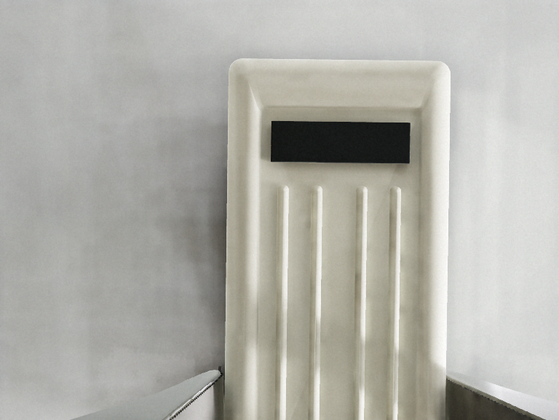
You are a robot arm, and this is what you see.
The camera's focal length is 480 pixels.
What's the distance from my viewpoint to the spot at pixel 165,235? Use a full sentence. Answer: The spot at pixel 165,235 is at a depth of 146 mm.
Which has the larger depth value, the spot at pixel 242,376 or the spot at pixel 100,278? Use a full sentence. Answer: Of the spot at pixel 242,376 and the spot at pixel 100,278, the more distant from the viewpoint is the spot at pixel 100,278.
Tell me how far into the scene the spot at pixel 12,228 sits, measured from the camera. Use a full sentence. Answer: The spot at pixel 12,228 appears at a camera distance of 145 mm.
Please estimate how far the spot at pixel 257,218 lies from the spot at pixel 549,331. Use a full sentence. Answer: The distance separating the spot at pixel 257,218 and the spot at pixel 549,331 is roughly 102 mm.
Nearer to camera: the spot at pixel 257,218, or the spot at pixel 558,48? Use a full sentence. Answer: Of the spot at pixel 257,218 and the spot at pixel 558,48, nearest the camera position is the spot at pixel 257,218.
